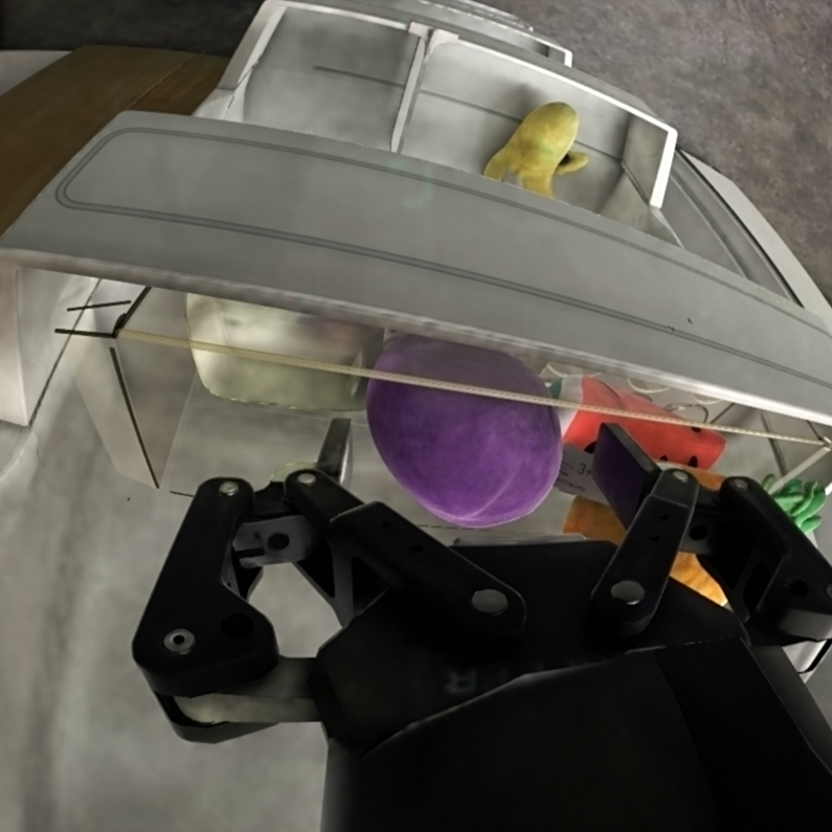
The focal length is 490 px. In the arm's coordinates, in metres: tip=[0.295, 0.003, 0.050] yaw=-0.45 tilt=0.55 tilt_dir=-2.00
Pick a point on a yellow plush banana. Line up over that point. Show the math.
Yellow plush banana: at (533, 162)
Spot straight below the gripper: (463, 350)
Offset right in the image ≈ 0.108 m
Offset up in the image ≈ -0.056 m (measured parallel to the ground, though from here the point appears above the landing spot)
Image right, in the arm's axes = (cos(yaw), sin(yaw)) = (cos(-0.45), sin(-0.45)) = (0.900, -0.435)
Image up, in the arm's axes = (-sin(yaw), cos(yaw)) = (0.435, 0.900)
Move = offset right × image right + offset up × image up = 0.108 × (0.900, -0.435) + (-0.056) × (0.435, 0.900) = (0.073, -0.097) m
Goal = tip + move = (0.295, 0.003) + (0.073, -0.097) = (0.368, -0.094) m
Length of the move = √(0.073² + (-0.097)²) = 0.121 m
Lined up to begin with (within 0.02 m)? 0.121 ≥ 0.02, so no
